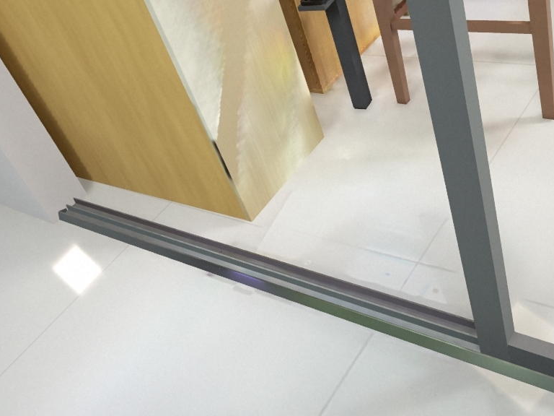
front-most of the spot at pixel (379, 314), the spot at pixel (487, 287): the spot at pixel (487, 287)
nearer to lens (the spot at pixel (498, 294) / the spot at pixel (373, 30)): the spot at pixel (498, 294)
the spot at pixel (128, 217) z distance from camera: 1.9 m
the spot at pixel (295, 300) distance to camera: 1.5 m
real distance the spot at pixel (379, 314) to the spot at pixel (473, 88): 0.6 m
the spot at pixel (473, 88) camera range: 0.9 m
